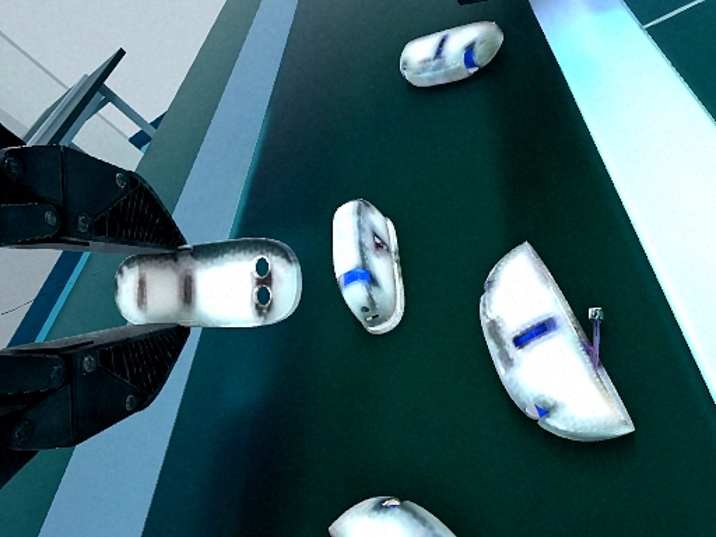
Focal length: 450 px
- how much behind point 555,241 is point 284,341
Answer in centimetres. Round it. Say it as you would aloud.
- eight centimetres
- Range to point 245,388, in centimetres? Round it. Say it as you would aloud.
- thirty-two centimetres
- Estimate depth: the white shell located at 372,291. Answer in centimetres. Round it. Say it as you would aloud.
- twenty-six centimetres
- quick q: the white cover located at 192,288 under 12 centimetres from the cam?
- nope
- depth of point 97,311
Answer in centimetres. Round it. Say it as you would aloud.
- fifty-six centimetres
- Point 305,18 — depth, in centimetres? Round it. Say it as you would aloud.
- seventy-four centimetres
